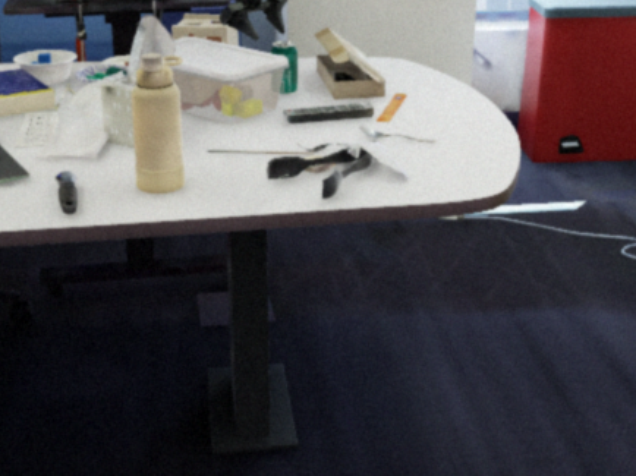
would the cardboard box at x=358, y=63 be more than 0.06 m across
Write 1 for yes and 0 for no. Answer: 1
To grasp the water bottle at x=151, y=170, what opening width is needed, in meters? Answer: 0.09
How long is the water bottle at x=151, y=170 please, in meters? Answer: 0.26
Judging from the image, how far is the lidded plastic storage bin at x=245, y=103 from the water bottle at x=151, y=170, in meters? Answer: 0.47
